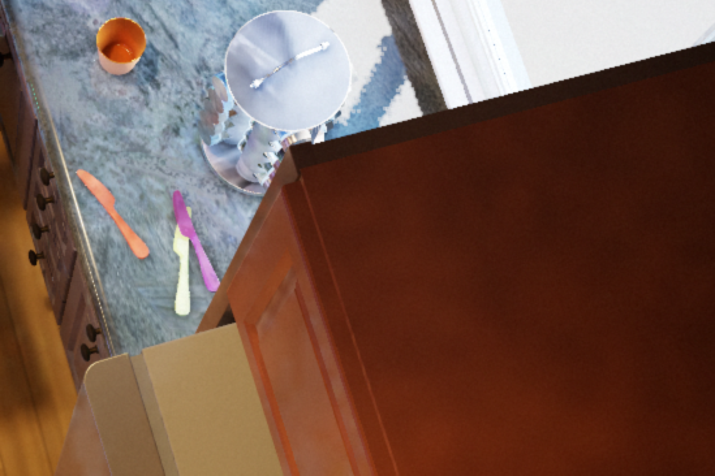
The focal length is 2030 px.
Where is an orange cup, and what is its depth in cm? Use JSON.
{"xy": [120, 53], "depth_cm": 321.9}
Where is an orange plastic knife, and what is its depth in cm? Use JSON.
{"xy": [102, 191], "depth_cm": 314.7}
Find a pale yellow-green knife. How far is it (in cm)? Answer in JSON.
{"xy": [184, 285], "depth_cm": 312.5}
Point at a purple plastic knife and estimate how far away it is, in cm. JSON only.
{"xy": [181, 212], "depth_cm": 315.9}
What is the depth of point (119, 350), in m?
3.08
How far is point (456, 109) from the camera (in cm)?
190.3
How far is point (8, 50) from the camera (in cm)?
350.0
